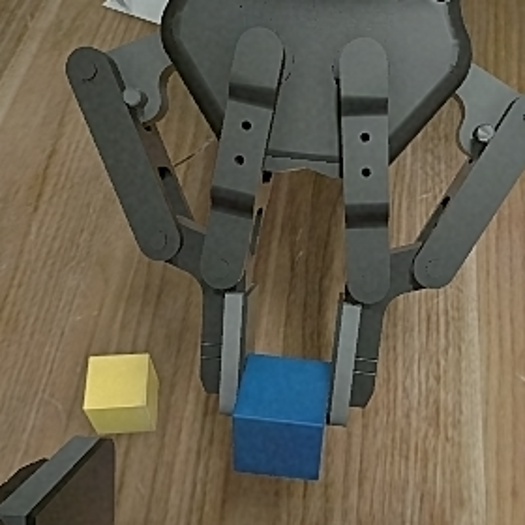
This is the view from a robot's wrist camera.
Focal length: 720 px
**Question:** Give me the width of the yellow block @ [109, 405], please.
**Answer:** 3.1 cm.

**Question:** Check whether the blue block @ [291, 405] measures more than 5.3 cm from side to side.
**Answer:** Nope.

